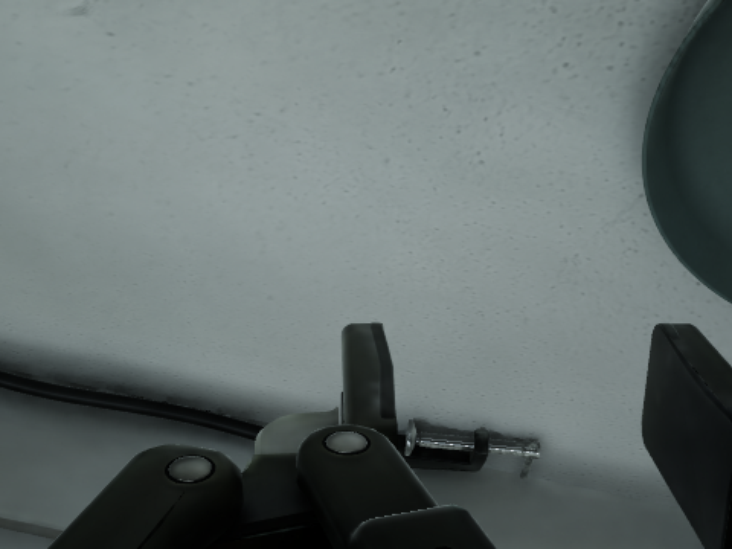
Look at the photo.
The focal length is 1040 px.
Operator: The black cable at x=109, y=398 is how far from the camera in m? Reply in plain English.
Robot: Estimated at 0.664 m.
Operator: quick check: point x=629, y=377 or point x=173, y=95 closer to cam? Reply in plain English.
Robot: I'd say point x=173, y=95.
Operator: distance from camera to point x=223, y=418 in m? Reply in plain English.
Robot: That's 0.676 m.
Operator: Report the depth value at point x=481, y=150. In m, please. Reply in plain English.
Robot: It's 0.469 m away.
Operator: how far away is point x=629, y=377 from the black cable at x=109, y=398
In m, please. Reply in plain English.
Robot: I get 0.322 m.
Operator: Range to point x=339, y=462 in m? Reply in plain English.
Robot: It's roughly 0.120 m from the lens.
